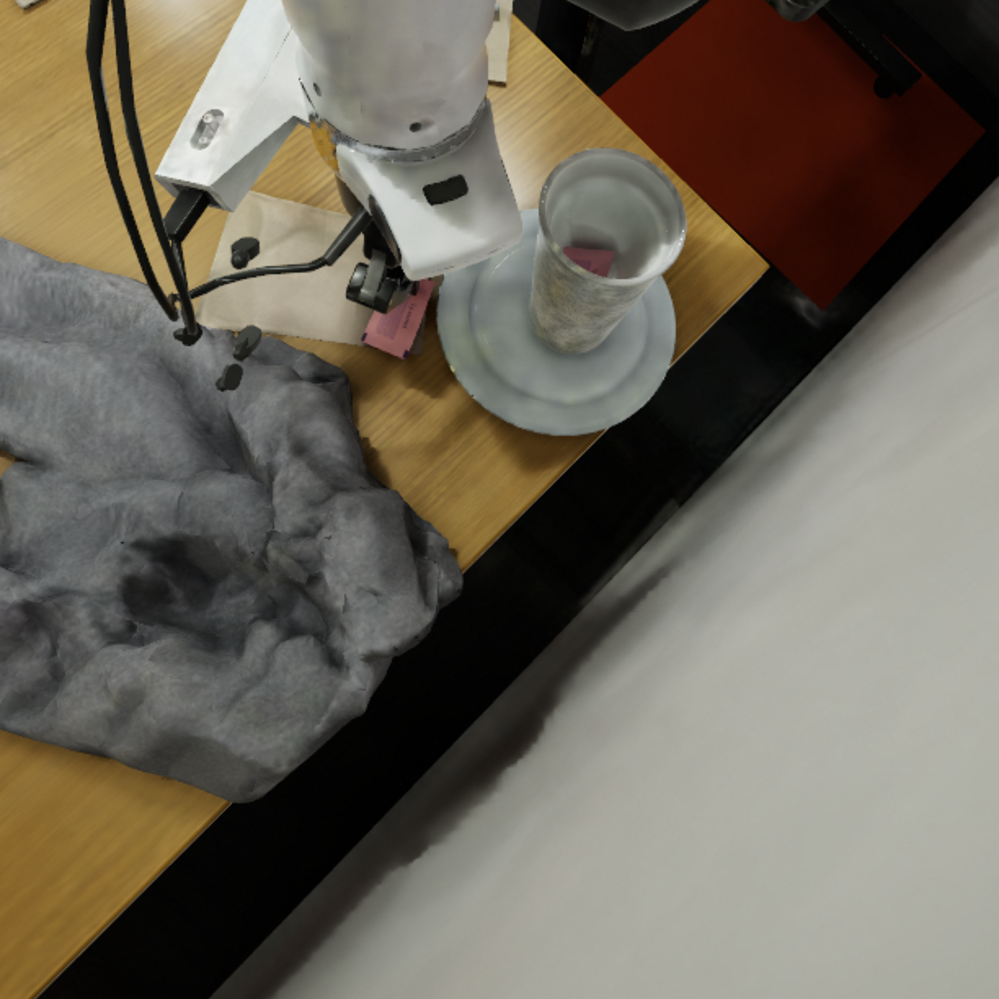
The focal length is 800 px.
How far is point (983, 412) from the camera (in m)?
0.486
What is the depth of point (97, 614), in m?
0.493
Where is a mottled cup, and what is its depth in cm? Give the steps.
Location: (643, 214)
Edge pixels: (537, 245), (677, 258)
Apparent span = √((677 - 537)² + (258 - 245)²) = 141 px
Actual span ≈ 8.6 cm
Depth = focal length · actual span / apparent span = 800 · 8.6 / 141 = 48.8 cm
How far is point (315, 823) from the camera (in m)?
1.231
